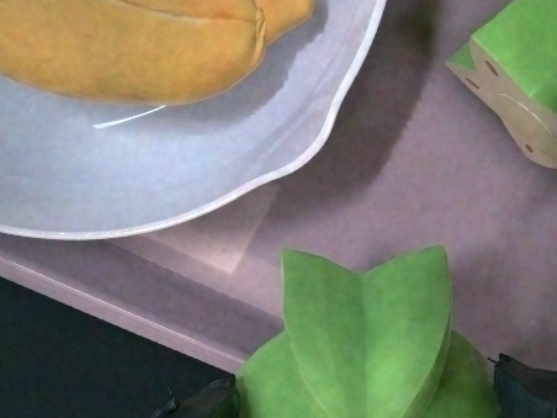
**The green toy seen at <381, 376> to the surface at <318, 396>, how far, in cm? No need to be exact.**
Close to 1 cm.

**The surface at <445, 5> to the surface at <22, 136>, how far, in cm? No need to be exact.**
Close to 9 cm.

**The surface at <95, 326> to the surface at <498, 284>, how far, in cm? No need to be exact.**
Close to 10 cm.

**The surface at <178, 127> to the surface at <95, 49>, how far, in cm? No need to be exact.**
Close to 4 cm.

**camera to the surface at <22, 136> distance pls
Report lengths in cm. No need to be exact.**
About 16 cm.

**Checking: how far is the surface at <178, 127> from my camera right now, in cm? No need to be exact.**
The depth is 16 cm.

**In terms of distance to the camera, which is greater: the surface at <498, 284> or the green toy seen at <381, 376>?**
It would be the surface at <498, 284>.

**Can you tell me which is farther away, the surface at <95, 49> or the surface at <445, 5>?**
Probably the surface at <445, 5>.

